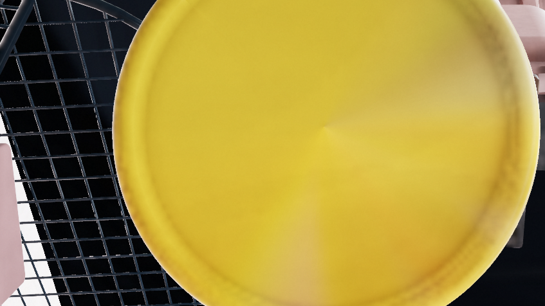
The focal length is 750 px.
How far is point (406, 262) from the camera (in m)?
0.10
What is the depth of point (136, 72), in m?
0.10
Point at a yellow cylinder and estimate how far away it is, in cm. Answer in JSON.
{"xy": [342, 196], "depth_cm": 10.4}
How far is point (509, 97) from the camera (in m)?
0.10
